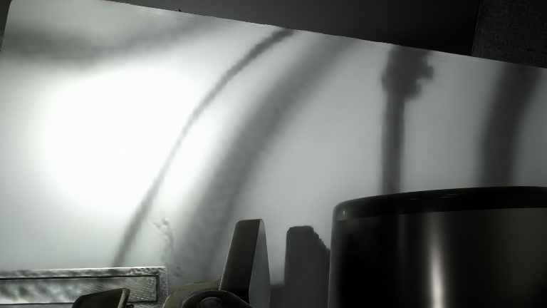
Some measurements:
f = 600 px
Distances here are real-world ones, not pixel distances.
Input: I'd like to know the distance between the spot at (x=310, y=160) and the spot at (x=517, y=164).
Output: ~0.062 m.
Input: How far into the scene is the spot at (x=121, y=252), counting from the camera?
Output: ~0.188 m.
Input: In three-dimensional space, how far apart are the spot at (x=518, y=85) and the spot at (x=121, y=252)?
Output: ~0.132 m.
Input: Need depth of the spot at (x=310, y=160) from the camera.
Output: ~0.185 m.
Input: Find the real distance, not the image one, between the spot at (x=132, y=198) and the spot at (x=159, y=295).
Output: ~0.031 m.
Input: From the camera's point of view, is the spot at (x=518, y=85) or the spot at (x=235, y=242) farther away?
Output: The spot at (x=518, y=85).
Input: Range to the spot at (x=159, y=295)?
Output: ~0.185 m.
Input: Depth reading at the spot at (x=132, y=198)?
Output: ~0.189 m.
